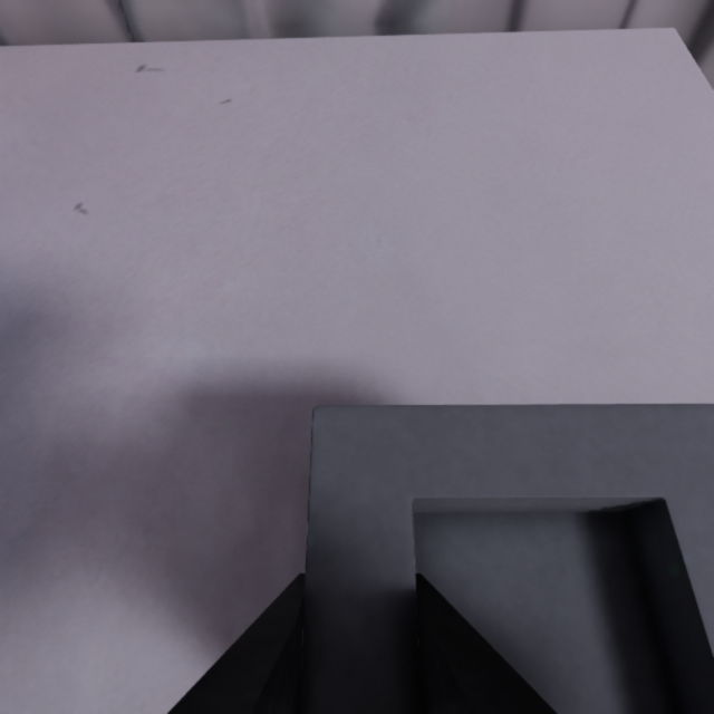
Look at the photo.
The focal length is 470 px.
Between point (225, 613) and point (320, 456), what's the distance?
1: 8.7 cm
2: 13.0 cm
2
distance from camera to point (504, 97)?
1: 143.6 cm
2: 69.5 cm
3: 33.6 cm
3
How far do you reckon point (504, 97) is from point (63, 218)?
1: 56.2 cm
2: 30.9 cm
3: 102.2 cm
2
